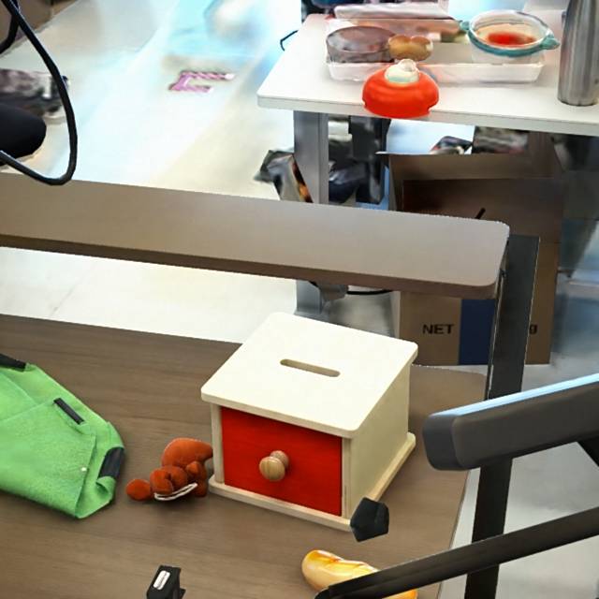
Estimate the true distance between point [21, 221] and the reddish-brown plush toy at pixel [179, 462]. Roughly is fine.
0.4 meters
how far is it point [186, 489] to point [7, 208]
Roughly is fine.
0.4 meters
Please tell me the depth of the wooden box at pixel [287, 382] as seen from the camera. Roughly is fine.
1.2 meters
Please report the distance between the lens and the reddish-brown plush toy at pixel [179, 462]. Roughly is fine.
1.3 meters
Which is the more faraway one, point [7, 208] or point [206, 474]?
Point [7, 208]
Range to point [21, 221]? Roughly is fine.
1.5 meters
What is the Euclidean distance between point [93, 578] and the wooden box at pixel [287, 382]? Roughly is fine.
0.2 meters
